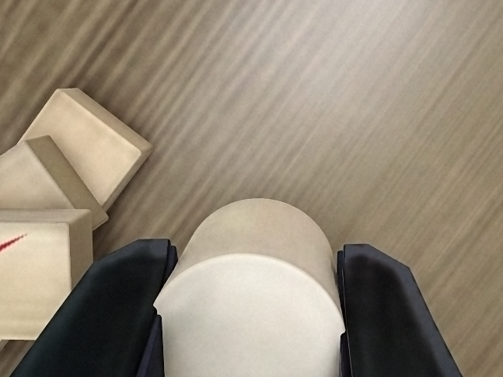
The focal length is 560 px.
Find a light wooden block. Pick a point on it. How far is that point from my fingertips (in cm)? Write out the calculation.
Where the fingertips would meet: at (254, 290), depth: about 9.6 cm
Light wooden block: at (100, 156), depth: about 15.8 cm
Ahead = object depth - fingertip depth = 15.8 - 9.6 = 6.2 cm
Right of the fingertips: about -4.8 cm
Down from the fingertips: about -2.2 cm
Straight-line distance = sqrt(ahead^2 + right^2 + down^2) = sqrt(6.2^2 + (-4.8)^2 + (-2.2)^2) = 8.1 cm
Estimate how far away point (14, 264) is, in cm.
13.2
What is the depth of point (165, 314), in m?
0.078
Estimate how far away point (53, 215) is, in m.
0.138
